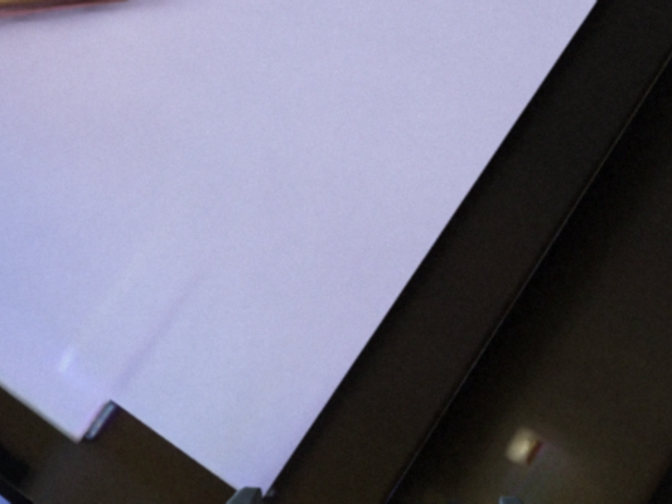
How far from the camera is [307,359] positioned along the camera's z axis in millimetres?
138

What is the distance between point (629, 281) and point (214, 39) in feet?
0.342

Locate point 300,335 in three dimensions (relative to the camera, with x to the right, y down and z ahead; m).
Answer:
(-0.007, 0.017, 0.139)

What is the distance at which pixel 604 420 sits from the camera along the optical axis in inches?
5.65

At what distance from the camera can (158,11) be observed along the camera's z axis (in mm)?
151

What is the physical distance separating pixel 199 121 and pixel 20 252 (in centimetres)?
4.7

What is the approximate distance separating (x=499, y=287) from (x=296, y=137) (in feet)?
0.172

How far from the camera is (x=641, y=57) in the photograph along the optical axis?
0.466 feet

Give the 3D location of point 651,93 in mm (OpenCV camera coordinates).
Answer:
(71, -36, 151)

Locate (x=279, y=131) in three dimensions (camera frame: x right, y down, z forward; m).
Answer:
(-0.012, -0.025, 0.145)

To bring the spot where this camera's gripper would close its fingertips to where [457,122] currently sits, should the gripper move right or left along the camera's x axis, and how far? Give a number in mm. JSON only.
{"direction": "right", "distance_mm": 19}

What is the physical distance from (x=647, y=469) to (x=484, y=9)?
0.103m

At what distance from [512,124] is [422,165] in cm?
2.0

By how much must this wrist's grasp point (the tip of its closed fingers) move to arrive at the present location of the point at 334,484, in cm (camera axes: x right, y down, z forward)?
(-0.7, 0.5, 3.1)

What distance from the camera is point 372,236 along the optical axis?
140 millimetres

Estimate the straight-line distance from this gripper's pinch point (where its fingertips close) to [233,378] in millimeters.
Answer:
46

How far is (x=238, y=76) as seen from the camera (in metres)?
0.147

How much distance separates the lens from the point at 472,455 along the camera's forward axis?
0.145 m

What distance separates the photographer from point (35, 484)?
14.1 centimetres

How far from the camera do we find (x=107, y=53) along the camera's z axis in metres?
0.150
